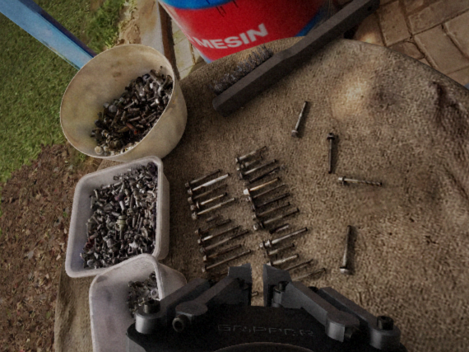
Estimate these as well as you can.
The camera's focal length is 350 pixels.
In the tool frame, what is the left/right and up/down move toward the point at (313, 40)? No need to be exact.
It's 0.07 meters right and 0.21 meters up in the gripper's frame.
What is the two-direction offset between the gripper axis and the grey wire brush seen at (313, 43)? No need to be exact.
Move 0.07 meters right and 0.21 meters up.
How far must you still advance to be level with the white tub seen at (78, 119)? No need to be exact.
0.27 meters more.
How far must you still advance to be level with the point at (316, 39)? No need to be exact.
0.22 meters more.
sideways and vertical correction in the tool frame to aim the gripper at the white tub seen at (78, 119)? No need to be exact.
Go 0.25 meters left and 0.12 meters up.
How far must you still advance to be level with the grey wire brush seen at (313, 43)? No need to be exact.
0.22 meters more.
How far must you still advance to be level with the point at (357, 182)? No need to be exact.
0.15 meters more.
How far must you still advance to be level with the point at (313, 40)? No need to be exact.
0.22 meters more.
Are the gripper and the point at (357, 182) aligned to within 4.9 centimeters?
No.
